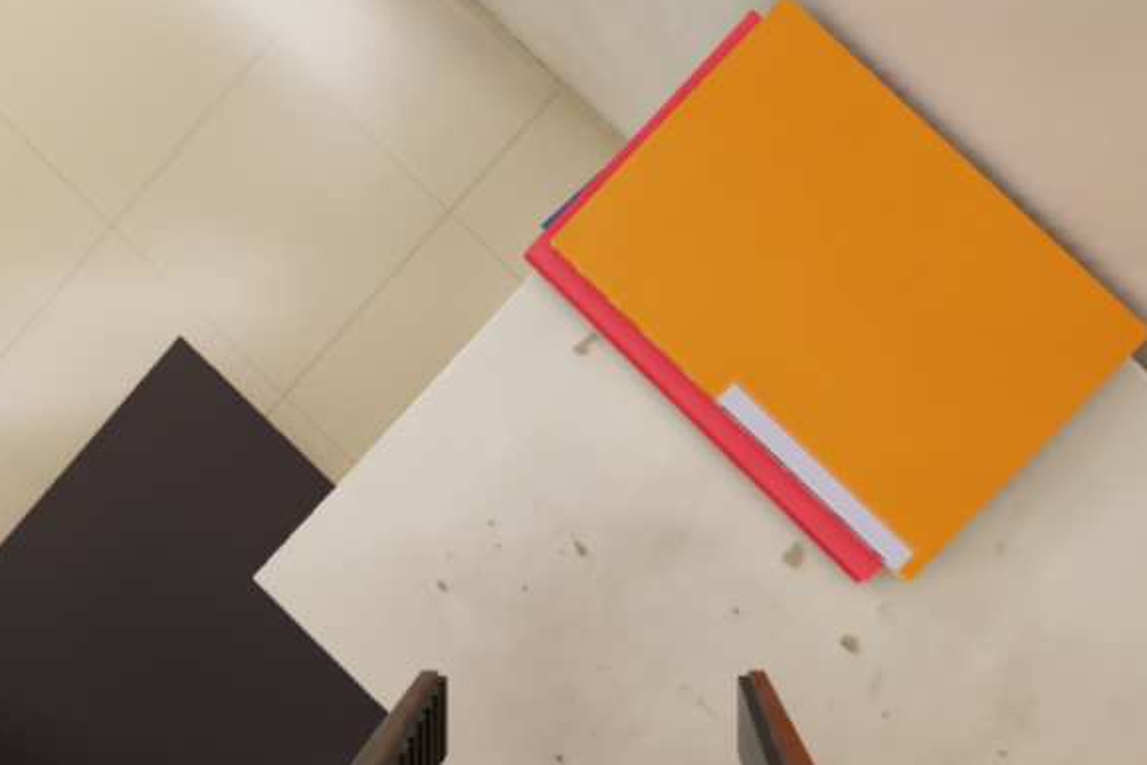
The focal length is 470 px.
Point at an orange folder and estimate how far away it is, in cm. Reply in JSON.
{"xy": [838, 217], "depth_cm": 33.4}
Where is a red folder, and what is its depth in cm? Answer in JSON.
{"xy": [638, 357], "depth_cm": 35.2}
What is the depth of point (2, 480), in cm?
119.7
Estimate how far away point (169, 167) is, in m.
1.154
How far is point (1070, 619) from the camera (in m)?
0.354
